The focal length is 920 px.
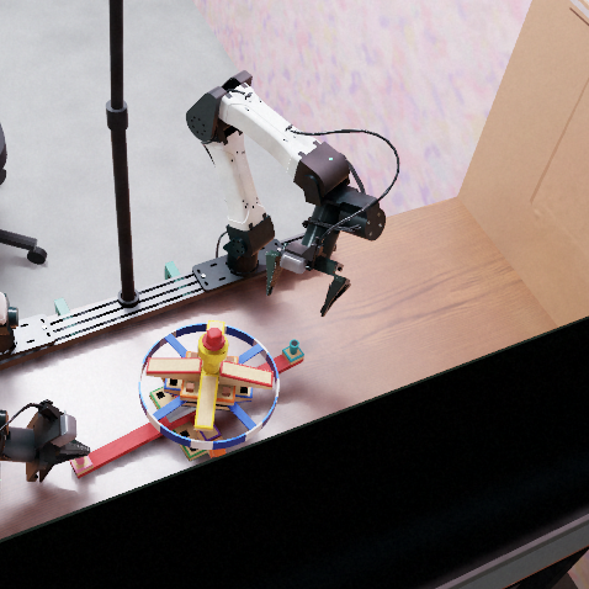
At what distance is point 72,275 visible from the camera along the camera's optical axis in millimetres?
2833

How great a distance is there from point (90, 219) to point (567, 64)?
1719 millimetres

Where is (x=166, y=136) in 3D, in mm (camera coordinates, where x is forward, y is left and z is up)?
(3266, 448, 557)

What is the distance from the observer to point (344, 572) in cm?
90.4

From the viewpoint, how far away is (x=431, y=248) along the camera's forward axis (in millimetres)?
2080

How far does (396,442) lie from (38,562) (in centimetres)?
27.3

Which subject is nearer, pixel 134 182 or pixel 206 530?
pixel 206 530

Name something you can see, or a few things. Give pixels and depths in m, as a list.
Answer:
- plank [97,457]: 1.636 m
- red-edged wooden block [184,365]: 1.615 m
- yellow-edged wooden block [203,413]: 1.574 m
- flywheel [166,338]: 1.696 m
- wooden toy [215,348]: 1.541 m

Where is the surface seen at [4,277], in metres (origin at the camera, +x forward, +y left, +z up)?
(2.795, 0.873, 0.049)

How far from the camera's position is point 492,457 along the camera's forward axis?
0.84 meters

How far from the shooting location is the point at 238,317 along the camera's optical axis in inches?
74.41

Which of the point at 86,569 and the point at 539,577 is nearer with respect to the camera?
the point at 86,569

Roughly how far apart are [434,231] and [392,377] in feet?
1.42

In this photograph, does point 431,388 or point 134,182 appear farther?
point 134,182

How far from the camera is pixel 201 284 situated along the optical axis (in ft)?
6.13

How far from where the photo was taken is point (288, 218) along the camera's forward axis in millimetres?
3097

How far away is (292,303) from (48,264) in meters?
1.19

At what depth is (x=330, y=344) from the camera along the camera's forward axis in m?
1.88
